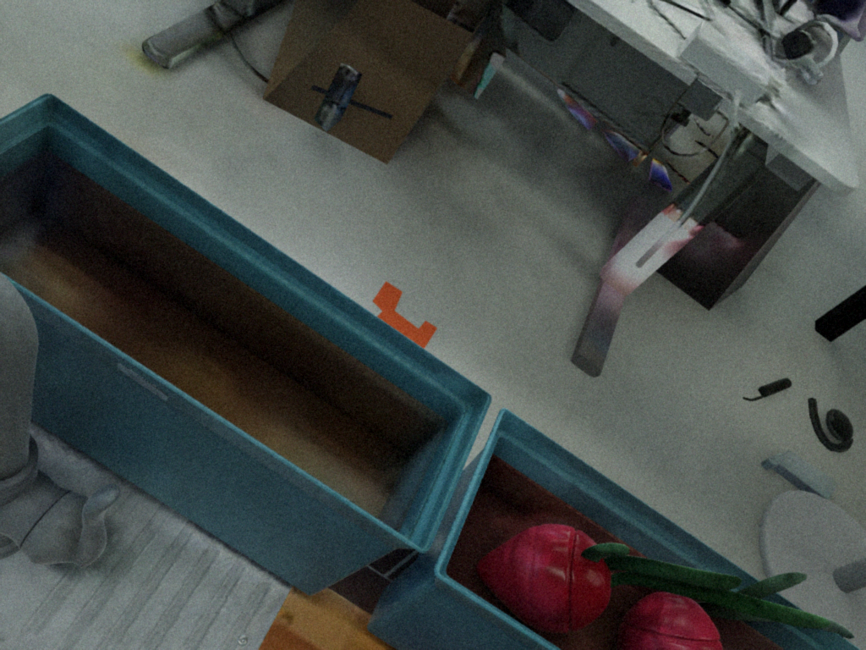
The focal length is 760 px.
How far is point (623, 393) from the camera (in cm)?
160.8
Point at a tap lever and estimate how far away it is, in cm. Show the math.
Pixel: (47, 545)
Edges: (54, 504), (102, 552)
Apparent span = √((102 - 54)² + (552 - 504)²) = 68 px
True span ≈ 3.3 cm
Distance from the camera = focal length × true span / apparent span = 760 × 3.3 / 68 = 36.9 cm
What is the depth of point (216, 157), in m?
1.444
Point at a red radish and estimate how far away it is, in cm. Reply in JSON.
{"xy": [559, 581], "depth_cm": 34.5}
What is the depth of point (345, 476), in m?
0.392
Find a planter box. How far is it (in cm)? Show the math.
Pixel: (135, 292)
Edges: (119, 473), (274, 246)
Apparent span = √((274 - 119)² + (473 - 246)²) = 275 px
True span ≈ 14.0 cm
Distance from the camera = focal length × true span / apparent span = 760 × 14.0 / 275 = 38.7 cm
